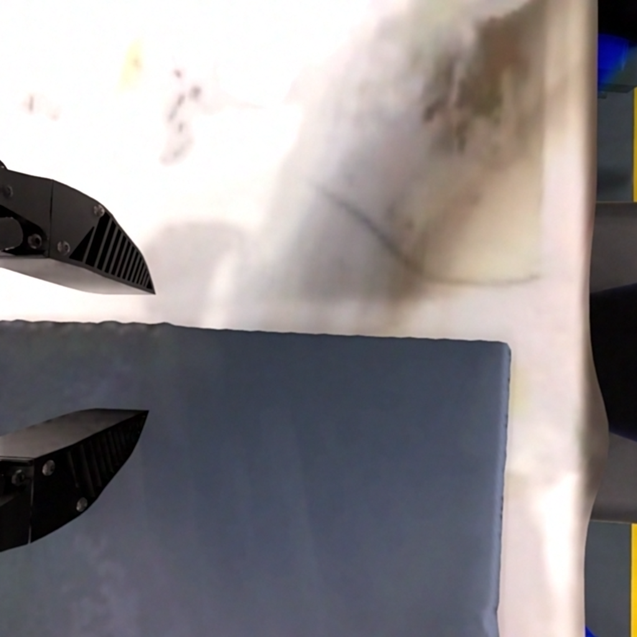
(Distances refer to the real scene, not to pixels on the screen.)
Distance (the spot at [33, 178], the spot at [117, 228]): 39 millimeters
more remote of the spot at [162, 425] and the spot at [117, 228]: The spot at [162, 425]
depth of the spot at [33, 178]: 108 millimeters
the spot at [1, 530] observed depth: 101 millimeters
